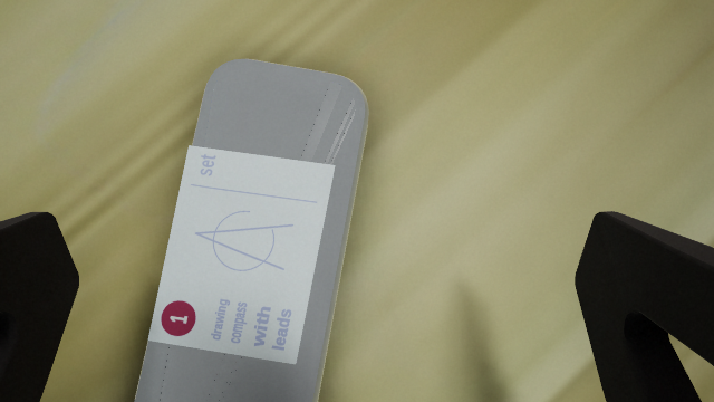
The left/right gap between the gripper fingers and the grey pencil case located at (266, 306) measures 1.7 centimetres to the left.
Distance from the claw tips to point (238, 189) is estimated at 5.4 centimetres.
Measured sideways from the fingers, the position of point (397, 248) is 1.6 centimetres to the right.
